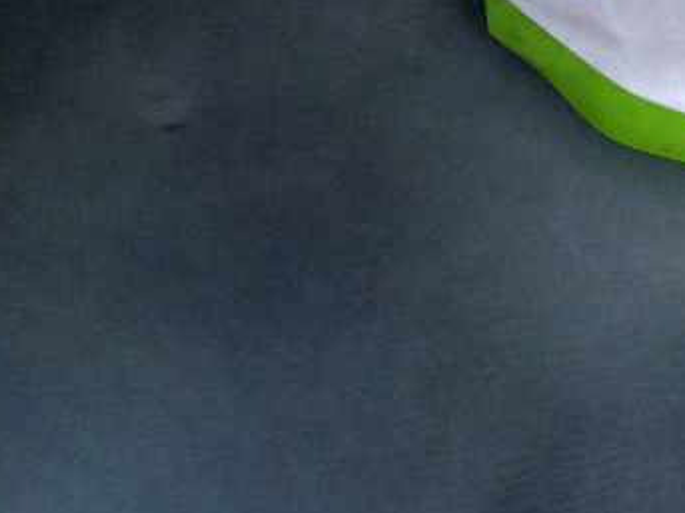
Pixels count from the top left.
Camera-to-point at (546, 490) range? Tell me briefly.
Roughly 14.8 cm from the viewpoint.

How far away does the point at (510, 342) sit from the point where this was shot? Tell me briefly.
It's about 16.3 cm away.

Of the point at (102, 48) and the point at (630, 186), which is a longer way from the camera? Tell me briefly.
The point at (102, 48) is deeper.

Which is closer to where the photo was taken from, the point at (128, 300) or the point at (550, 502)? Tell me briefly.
The point at (550, 502), it seems.

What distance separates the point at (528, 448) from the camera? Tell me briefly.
I'd estimate 15.3 cm.

